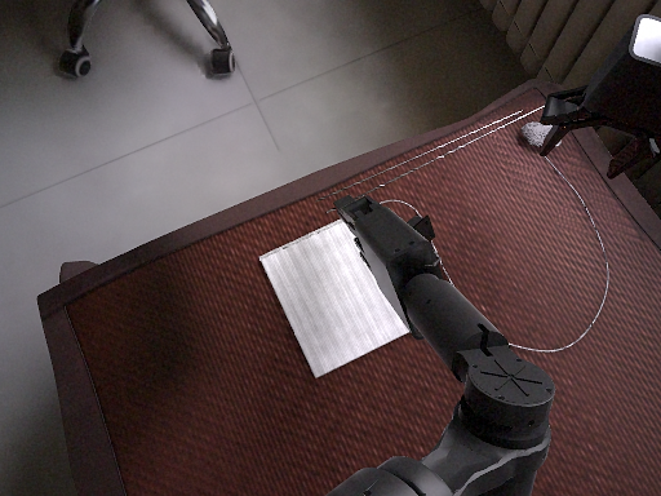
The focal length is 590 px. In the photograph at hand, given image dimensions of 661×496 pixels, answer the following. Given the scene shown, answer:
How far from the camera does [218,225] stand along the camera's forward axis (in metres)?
0.789

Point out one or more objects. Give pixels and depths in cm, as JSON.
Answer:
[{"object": "black office chair", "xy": [72, 62], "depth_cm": 128.7}]

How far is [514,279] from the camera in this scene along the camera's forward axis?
29.96 inches

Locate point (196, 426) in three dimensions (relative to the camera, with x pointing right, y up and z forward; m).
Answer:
(-0.161, -0.215, 0.715)

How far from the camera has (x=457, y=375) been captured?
1.427ft

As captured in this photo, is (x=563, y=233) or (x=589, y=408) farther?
(x=563, y=233)

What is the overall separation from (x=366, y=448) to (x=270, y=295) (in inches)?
8.71

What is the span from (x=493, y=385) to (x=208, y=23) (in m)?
1.088

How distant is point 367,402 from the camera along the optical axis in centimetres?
72.0

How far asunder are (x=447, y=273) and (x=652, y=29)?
0.368 m

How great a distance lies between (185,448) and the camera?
2.323ft

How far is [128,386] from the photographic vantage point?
28.76 inches

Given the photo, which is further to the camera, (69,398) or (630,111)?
(69,398)

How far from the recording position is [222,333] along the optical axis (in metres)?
0.748

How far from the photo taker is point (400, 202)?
0.792 meters

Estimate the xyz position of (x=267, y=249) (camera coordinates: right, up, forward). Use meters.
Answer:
(-0.082, -0.003, 0.779)

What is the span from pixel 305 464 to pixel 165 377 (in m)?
0.200

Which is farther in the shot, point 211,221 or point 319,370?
point 211,221
